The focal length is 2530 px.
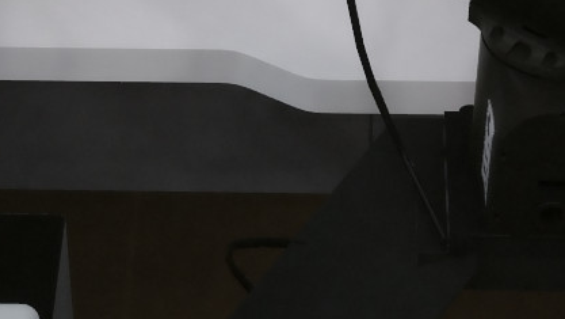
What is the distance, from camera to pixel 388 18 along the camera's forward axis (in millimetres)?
1426

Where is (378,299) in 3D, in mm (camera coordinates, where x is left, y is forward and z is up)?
(-47, 1240, -68)

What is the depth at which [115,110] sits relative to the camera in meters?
2.22

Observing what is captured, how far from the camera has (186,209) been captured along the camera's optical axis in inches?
93.74

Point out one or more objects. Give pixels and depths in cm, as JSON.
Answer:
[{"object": "black wire", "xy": [255, 240], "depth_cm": 130.7}]

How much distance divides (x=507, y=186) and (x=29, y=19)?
34.7 cm

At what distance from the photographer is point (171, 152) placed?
2.25 meters

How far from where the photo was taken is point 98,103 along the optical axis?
2212 mm

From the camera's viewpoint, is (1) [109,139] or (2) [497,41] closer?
(2) [497,41]

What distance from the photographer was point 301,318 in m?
1.25

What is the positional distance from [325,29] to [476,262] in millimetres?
237

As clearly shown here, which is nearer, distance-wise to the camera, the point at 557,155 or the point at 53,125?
the point at 557,155

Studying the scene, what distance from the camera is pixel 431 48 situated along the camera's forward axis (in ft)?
4.62

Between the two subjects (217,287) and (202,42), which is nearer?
(202,42)

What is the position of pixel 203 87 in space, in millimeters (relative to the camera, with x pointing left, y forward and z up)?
(68, 2196, 62)

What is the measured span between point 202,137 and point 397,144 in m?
1.02

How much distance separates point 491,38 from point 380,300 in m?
0.14

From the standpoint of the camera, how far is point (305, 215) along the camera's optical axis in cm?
237.5
